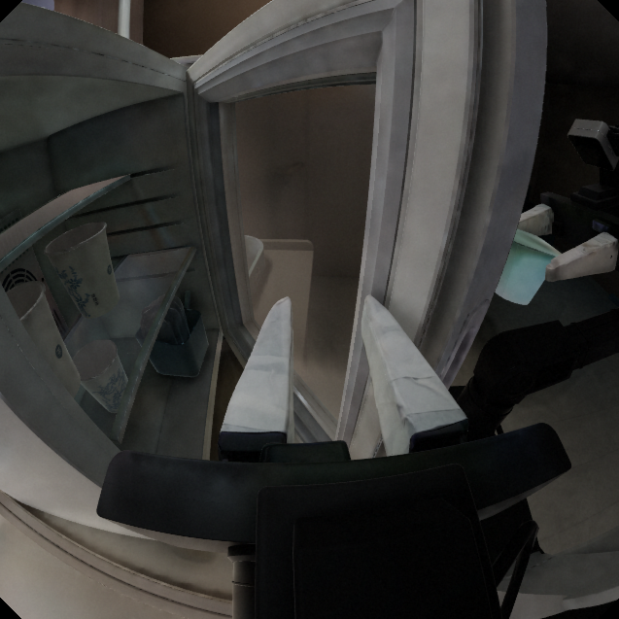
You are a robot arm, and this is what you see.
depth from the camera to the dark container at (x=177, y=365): 14.7 inches
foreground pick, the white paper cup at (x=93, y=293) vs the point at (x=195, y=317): The white paper cup at (x=93, y=293)
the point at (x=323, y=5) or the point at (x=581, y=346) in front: The point at (x=323, y=5)
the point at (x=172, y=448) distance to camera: 12.0 inches
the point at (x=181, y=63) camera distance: 9.3 inches
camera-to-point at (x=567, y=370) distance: 10.4 inches
